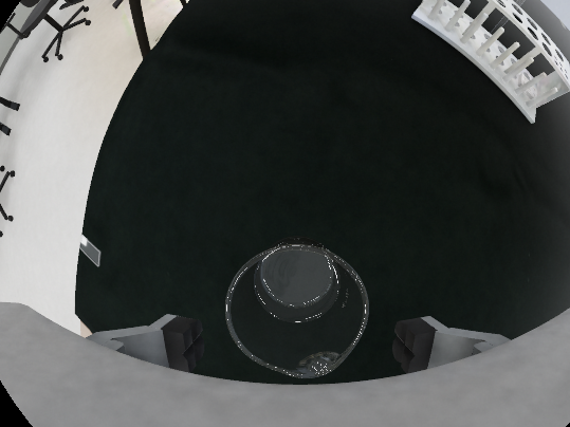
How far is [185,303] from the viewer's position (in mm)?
206

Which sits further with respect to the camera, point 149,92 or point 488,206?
point 149,92

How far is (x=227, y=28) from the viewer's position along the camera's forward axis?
21.4cm

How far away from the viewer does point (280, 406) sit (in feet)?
0.095

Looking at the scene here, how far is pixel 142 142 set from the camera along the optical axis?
0.701 ft

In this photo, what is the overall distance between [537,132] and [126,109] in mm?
551

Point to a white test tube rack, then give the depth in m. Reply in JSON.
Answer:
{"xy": [488, 59], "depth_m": 0.187}

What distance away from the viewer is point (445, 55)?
0.200 metres

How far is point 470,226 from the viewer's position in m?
0.193

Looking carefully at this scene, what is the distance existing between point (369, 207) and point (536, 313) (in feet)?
1.060

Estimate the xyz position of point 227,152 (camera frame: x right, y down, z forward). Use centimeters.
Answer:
(-5.2, -5.5, 20.8)

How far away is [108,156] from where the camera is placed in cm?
21.6

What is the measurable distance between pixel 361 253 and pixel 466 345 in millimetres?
147

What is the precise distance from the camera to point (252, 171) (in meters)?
0.206

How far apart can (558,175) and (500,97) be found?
167 mm

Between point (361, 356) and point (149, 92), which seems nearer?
point (361, 356)

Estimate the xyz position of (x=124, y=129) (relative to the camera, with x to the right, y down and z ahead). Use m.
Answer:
(-0.183, -0.092, 0.216)

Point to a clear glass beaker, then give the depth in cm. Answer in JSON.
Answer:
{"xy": [290, 312], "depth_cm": 16.5}
